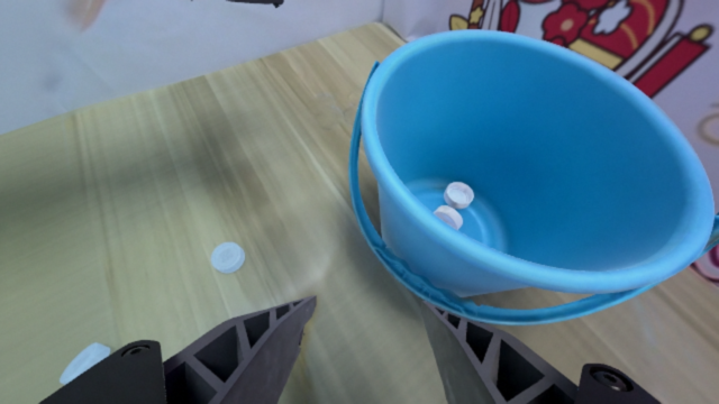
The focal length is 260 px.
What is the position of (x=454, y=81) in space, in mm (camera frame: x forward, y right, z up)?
(239, 87, 110)

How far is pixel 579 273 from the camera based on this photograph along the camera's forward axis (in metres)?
0.118

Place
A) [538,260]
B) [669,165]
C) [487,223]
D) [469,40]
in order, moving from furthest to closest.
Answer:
[487,223], [538,260], [469,40], [669,165]

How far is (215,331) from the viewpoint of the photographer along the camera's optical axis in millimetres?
71

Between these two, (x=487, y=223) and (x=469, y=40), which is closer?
(x=469, y=40)

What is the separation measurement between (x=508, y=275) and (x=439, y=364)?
0.200 feet

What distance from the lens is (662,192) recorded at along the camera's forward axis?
16.3cm

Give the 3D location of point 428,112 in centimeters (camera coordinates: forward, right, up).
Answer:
(25.9, 6.8, 8.9)

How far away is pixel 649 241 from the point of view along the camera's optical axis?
0.482 ft

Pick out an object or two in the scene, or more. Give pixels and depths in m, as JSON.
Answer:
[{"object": "bottle cap", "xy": [226, 253], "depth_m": 0.287}, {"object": "blue plastic bucket", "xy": [529, 121], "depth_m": 0.253}]

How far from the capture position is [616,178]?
19.8 cm

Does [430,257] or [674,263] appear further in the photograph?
[430,257]

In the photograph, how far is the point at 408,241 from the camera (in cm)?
19.3

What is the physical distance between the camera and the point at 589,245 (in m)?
0.193

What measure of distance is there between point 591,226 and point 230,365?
255 millimetres

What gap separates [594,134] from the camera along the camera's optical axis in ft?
0.703

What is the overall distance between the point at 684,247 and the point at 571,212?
0.111m

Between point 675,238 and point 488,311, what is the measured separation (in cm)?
10.9
